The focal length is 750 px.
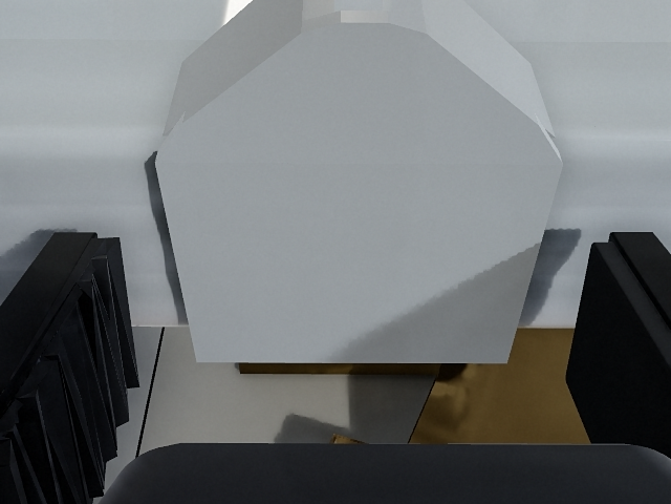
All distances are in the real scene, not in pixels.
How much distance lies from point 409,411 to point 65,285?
704mm

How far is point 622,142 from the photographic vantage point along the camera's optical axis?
4.51 inches

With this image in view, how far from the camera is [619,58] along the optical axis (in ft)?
0.424

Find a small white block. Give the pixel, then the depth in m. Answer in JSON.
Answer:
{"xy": [376, 247], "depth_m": 0.123}

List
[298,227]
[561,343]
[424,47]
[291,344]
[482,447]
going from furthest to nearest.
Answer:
[561,343]
[291,344]
[298,227]
[424,47]
[482,447]

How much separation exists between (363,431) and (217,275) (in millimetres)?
658

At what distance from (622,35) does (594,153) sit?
35 millimetres

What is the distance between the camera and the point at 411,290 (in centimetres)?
13.0

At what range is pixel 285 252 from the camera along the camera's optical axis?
12.4 centimetres

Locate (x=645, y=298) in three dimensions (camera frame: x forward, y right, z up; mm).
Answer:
(99, 41, -6)

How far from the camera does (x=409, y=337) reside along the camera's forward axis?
14.0 cm

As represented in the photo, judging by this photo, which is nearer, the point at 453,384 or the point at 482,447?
the point at 482,447

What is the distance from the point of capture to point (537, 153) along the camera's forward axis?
0.358ft

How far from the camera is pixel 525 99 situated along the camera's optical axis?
0.365ft

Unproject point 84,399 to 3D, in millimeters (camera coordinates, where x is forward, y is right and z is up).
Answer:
(100, -33, -20)

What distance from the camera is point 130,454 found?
740mm

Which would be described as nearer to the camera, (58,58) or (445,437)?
(58,58)

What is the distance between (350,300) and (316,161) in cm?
3.2
